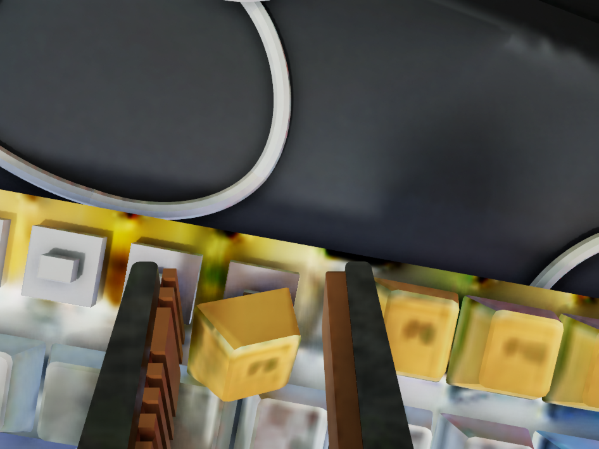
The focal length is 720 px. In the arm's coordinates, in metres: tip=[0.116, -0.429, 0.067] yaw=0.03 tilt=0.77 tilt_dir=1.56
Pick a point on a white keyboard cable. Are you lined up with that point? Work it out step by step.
White keyboard cable: at (71, 194)
Going straight down, the gripper lands at: (252, 298)
Offset right in the image ~ -0.037 m
Offset up in the image ~ 0.020 m
Image right, in the arm's axes = (cos(yaw), sin(yaw)) = (cos(0.03), sin(0.03)) = (1.000, 0.030)
Image up, in the arm's axes = (-sin(yaw), cos(yaw)) = (-0.030, 1.000)
Move = offset right * image right + offset up * image up = -0.037 * (1.000, 0.030) + 0.020 * (-0.030, 1.000) = (-0.038, 0.019) m
New position = tip + move = (0.116, -0.429) + (-0.038, 0.019) = (0.078, -0.410) m
Distance to move = sqrt((-0.038)**2 + 0.019**2) = 0.042 m
Lined up (within 0.02 m)? 0.042 >= 0.02, so no
